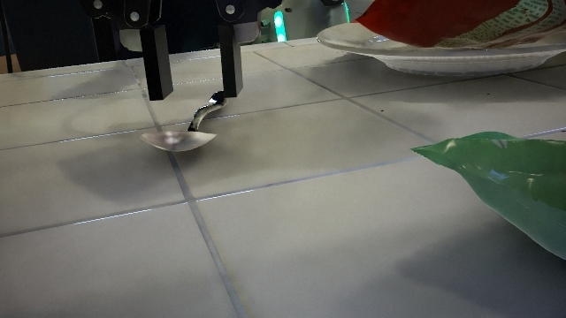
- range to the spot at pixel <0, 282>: 17 centimetres.
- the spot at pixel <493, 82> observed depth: 35 centimetres.
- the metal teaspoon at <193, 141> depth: 25 centimetres.
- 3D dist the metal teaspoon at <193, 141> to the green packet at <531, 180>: 14 centimetres.
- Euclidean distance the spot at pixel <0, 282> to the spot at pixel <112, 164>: 10 centimetres.
